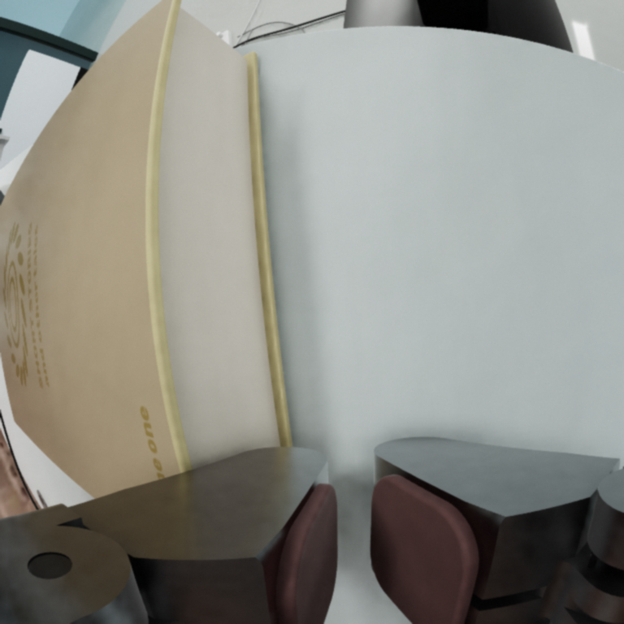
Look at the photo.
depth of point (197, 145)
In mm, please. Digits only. 66
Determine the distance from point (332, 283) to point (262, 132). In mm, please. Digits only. 54
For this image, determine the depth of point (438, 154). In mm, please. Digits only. 68
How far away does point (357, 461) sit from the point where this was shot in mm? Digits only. 83
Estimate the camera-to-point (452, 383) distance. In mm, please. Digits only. 71
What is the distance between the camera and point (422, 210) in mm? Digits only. 71
